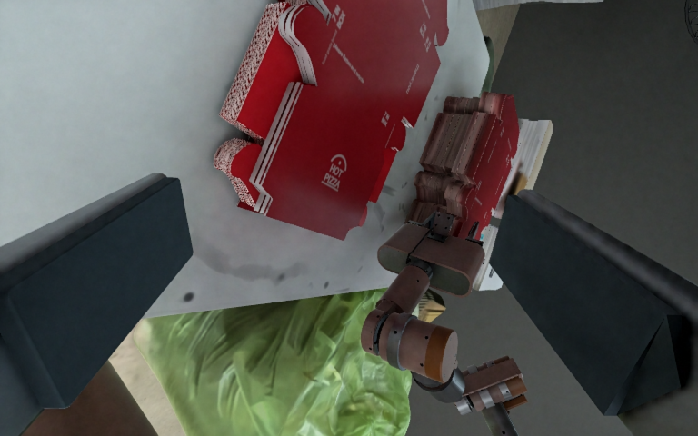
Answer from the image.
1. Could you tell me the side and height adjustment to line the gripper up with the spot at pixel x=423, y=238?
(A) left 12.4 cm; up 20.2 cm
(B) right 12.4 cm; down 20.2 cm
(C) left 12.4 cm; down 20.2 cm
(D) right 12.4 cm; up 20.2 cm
B
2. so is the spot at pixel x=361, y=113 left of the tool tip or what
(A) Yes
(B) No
B
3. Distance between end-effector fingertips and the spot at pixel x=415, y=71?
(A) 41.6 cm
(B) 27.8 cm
A
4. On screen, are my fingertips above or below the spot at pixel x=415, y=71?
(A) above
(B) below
B
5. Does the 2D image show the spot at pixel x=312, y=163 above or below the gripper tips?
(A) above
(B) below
A
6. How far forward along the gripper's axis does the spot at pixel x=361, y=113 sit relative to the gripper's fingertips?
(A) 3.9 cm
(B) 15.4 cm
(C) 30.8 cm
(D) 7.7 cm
C
